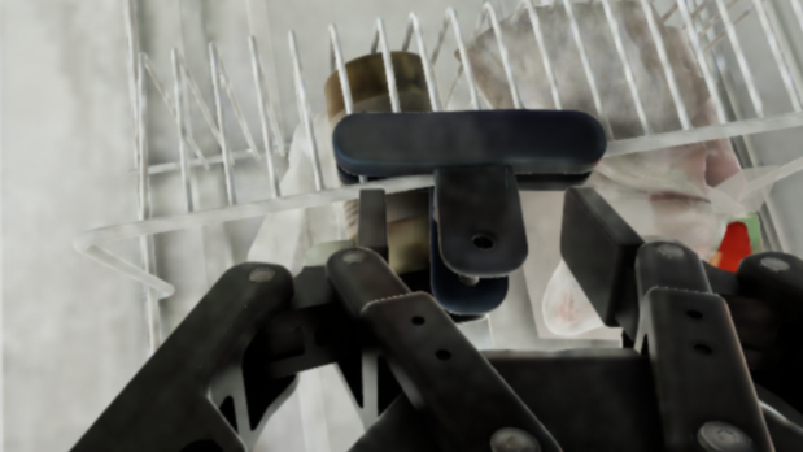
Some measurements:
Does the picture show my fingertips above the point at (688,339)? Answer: yes
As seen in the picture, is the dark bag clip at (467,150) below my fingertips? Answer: no
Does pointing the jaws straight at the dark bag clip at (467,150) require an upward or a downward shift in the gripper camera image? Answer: up
